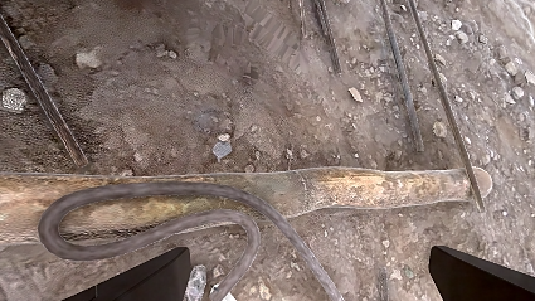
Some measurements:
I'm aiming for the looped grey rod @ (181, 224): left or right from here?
left
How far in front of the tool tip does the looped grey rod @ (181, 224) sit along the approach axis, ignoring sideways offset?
0.109 metres
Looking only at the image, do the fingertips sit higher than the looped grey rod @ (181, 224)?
no
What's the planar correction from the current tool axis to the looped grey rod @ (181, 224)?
left: 0.085 metres, down: 0.033 metres
